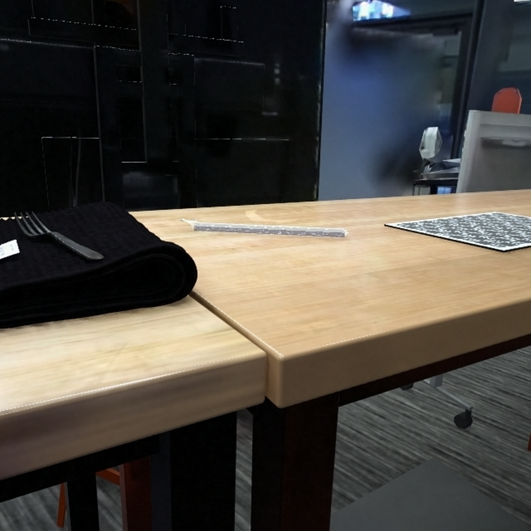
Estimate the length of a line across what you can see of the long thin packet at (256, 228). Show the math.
Actual size ≈ 21.8 cm
Opposite edges: (190, 224), (346, 234)
Size in the image = √((346 - 190)² + (234 - 224)²) = 156 px
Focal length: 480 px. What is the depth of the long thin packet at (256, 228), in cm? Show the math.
Depth = focal length · actual size / size in the image = 480 · 21.8 / 156 = 67.1 cm
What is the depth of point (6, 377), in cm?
27.4
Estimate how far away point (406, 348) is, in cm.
36.5
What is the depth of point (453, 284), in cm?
46.9
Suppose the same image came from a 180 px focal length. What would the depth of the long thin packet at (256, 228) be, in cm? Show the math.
Depth = focal length · actual size / size in the image = 180 · 21.8 / 156 = 25.2 cm
